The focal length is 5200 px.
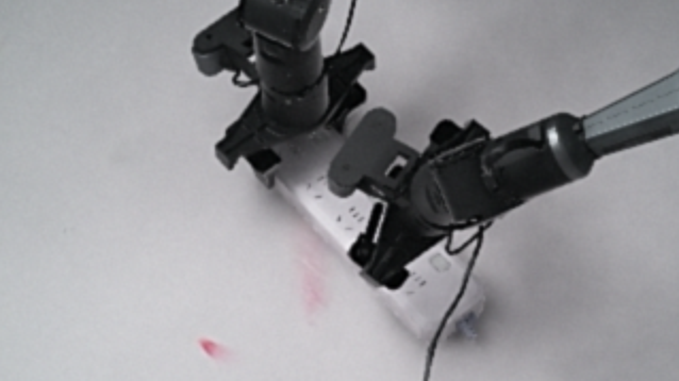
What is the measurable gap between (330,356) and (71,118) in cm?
33.7

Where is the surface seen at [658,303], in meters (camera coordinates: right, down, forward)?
(0.276, 0.098, 4.492)

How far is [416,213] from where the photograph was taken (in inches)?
170.35

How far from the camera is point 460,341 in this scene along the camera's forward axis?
14.683 feet

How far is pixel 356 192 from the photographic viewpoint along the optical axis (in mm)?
4523

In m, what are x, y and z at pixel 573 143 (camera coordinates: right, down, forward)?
(0.189, -0.038, 4.191)

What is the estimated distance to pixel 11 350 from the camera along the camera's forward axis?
14.697ft

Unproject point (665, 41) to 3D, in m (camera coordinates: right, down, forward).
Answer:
(0.291, -0.133, 4.636)

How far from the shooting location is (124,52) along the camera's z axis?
15.225 ft

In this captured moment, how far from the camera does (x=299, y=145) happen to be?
4.55 metres

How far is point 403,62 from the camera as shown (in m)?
4.63

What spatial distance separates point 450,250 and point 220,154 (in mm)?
216

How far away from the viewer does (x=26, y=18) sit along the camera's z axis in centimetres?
466.2

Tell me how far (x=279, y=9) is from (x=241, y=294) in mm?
295

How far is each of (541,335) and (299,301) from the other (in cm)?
21.3

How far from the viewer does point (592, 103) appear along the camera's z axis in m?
4.60
